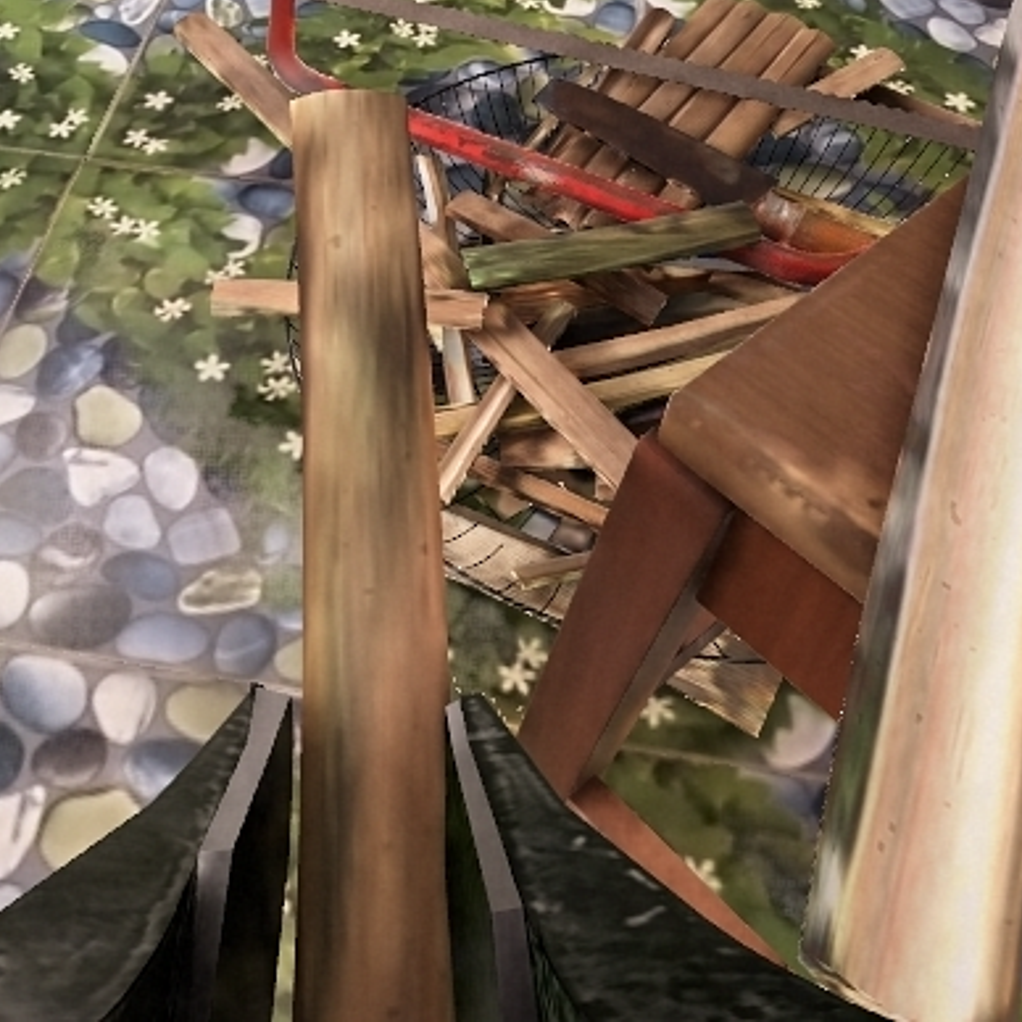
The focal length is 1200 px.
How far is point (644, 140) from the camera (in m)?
0.80
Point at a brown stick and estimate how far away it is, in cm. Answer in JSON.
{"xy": [356, 891], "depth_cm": 13.7}
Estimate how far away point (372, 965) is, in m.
0.13
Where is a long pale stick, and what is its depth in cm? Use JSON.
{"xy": [965, 799], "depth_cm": 22.5}
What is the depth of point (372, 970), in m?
0.13
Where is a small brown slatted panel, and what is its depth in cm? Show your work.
Pixel: (725, 35)
Endpoints: (645, 14), (900, 73)
Apparent size = √((900 - 645)² + (73 - 14)²) = 262 px
Real size ≈ 18.0 cm
Distance = focal length · real size / apparent size = 1200 · 18.0 / 262 = 82.4 cm
